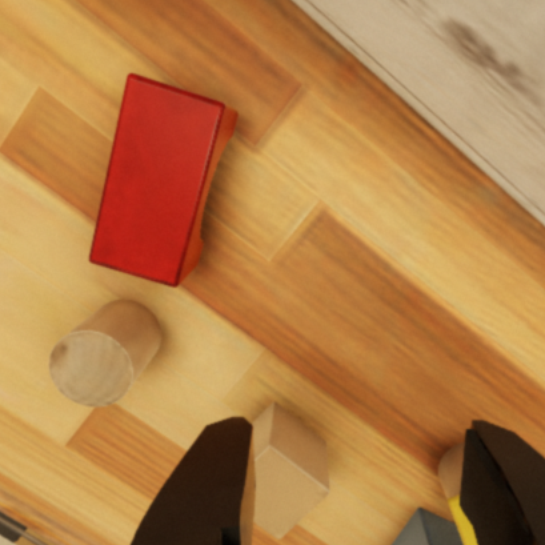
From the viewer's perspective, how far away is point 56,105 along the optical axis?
159 mm

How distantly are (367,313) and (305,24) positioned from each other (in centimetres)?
10.9

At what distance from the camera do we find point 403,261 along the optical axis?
165mm

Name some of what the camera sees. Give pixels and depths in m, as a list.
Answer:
- cylinder (119, 340): 0.152 m
- red arch block (172, 161): 0.132 m

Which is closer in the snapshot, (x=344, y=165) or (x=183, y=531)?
(x=183, y=531)

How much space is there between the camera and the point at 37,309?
18.3 centimetres

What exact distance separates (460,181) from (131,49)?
0.127 m

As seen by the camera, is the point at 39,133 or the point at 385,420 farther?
the point at 385,420

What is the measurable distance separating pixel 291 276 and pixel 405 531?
0.420 ft

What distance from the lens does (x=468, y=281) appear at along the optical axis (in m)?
0.166

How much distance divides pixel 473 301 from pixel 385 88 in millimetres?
89

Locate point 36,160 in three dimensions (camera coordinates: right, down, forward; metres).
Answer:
(-0.086, -0.042, 0.165)

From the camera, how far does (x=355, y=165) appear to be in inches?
6.15

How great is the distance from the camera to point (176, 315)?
0.588 ft

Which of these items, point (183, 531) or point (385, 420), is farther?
point (385, 420)

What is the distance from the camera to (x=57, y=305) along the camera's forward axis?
18.2 cm

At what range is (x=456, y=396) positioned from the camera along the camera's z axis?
0.592ft

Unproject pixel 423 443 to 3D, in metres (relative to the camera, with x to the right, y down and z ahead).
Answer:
(0.066, 0.073, 0.188)
